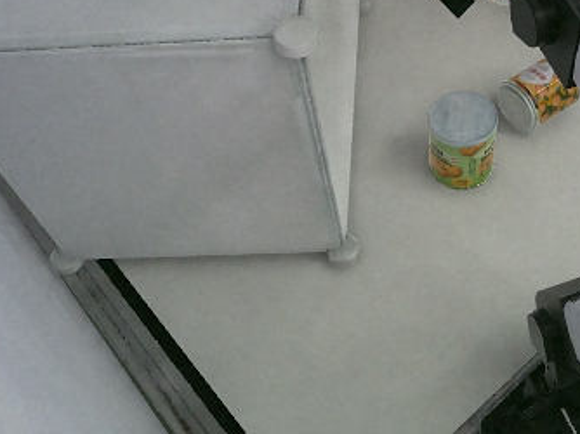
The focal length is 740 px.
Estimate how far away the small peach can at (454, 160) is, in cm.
83.4
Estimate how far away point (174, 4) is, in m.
0.594
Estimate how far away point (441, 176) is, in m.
0.838
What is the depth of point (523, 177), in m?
0.850
